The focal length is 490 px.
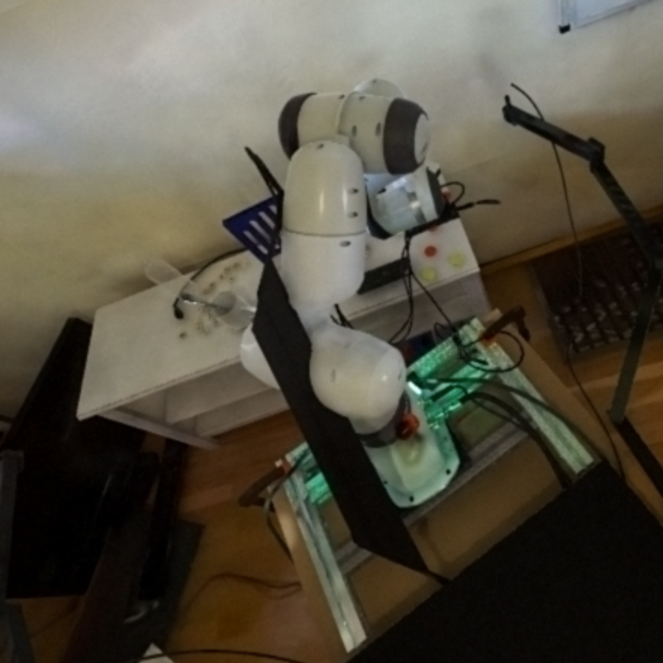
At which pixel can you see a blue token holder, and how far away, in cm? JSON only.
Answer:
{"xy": [241, 226], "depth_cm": 131.8}

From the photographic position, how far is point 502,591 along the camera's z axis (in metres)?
0.80

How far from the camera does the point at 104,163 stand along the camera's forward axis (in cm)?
131.0

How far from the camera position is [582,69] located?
110.9cm

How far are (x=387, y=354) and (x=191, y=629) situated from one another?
1.59m

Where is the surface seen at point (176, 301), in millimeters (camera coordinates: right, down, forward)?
(-455, -117, 1607)

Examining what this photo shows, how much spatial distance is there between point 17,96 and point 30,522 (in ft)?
4.25

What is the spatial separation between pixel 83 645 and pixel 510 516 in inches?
67.50

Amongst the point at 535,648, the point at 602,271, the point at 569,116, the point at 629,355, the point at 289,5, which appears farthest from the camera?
the point at 602,271

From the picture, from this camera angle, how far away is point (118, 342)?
1.65 metres

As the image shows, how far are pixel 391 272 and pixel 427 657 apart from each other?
2.598ft

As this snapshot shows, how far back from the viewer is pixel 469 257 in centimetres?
122.4

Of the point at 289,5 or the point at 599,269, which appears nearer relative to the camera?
the point at 289,5

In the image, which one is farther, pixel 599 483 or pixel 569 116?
pixel 569 116

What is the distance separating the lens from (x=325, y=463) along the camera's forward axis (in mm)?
692

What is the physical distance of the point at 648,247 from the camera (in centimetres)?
69.5

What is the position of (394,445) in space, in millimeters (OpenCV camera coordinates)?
(118, 183, 871)

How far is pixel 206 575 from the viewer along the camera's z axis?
191.0 cm
